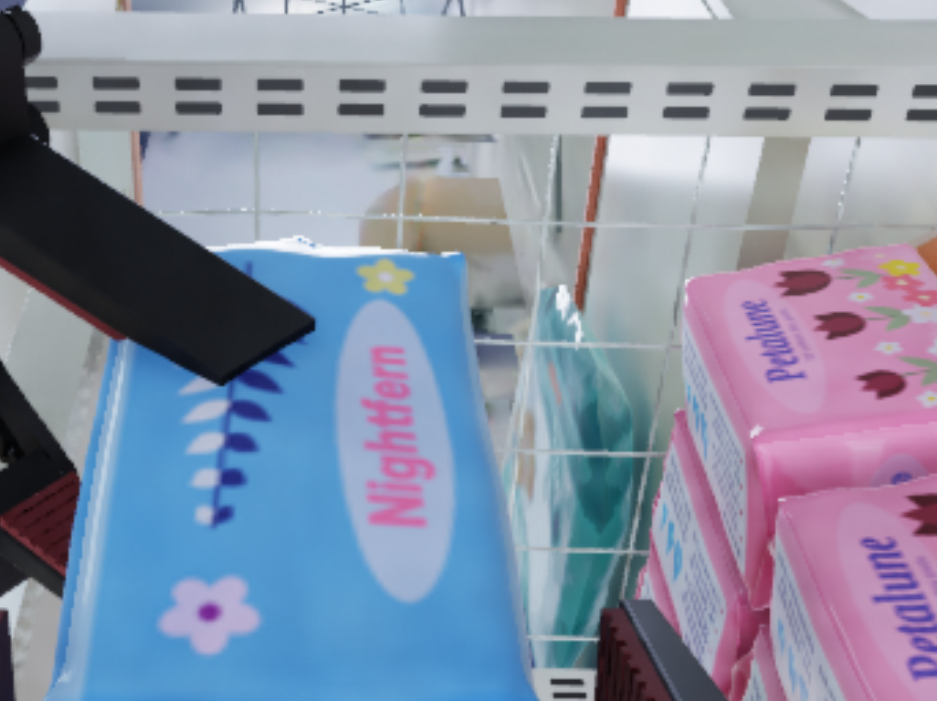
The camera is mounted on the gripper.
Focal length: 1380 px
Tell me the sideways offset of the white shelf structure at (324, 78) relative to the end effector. Right: 0.8cm
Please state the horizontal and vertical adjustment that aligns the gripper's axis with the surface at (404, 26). Right: 4.3cm, up: 8.5cm
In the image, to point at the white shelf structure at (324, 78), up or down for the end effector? Up
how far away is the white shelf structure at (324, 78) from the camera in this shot About 55.6cm
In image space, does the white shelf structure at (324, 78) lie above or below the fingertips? Above
